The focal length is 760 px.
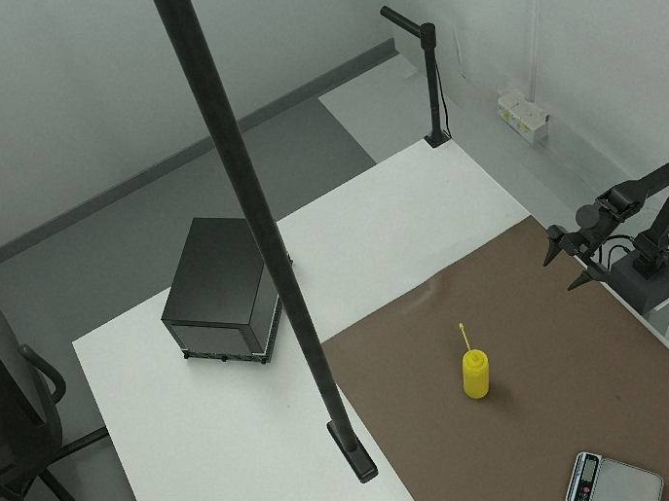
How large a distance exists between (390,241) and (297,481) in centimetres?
80.8

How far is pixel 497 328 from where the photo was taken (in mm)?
2171

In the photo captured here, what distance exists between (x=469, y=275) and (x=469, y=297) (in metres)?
0.076

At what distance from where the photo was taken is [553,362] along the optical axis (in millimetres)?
2082

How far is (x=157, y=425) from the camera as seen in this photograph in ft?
7.123

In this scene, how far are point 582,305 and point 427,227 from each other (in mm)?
538

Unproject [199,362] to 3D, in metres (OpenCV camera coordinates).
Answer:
(-0.407, 0.337, 2.271)

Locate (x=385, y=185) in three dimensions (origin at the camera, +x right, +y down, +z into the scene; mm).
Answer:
(170, -219, 2552)

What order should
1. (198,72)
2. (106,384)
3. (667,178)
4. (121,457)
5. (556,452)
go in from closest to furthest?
1. (198,72)
2. (667,178)
3. (556,452)
4. (121,457)
5. (106,384)

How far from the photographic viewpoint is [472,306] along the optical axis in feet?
7.296

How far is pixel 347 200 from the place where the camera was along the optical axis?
2.540 m

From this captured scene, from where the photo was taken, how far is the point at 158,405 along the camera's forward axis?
220.9 cm

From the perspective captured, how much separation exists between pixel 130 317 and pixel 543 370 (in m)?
1.272

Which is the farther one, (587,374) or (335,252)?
(335,252)

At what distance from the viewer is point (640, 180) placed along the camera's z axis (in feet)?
5.970

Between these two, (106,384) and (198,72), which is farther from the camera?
(106,384)

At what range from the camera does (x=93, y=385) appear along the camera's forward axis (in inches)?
89.93
